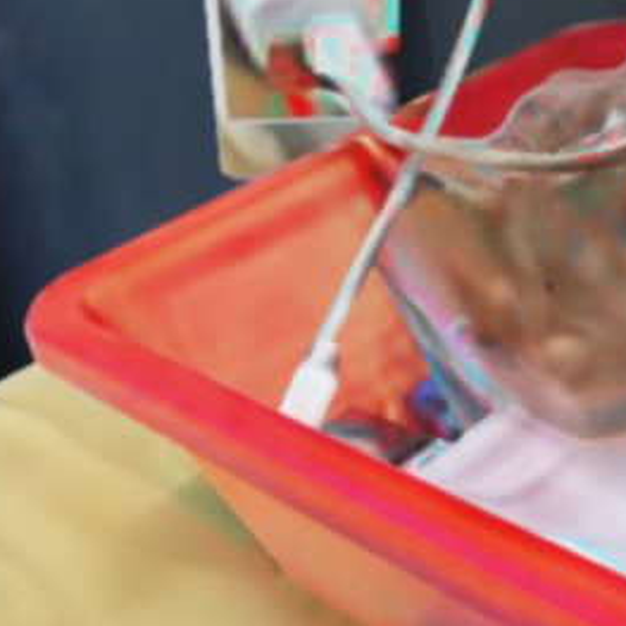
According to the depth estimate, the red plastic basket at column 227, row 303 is 31.1 cm from the camera.
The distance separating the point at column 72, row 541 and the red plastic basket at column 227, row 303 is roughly 9.0 cm.
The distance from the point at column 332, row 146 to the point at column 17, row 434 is 14.9 cm.
